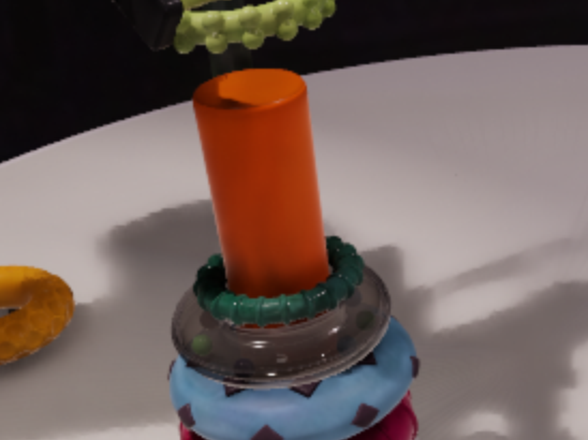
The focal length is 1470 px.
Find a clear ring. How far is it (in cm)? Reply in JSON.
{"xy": [301, 355], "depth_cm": 52.7}
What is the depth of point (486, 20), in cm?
166.1
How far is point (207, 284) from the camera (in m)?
0.545
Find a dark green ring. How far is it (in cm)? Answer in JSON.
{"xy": [222, 301], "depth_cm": 53.4}
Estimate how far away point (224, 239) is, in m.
0.535
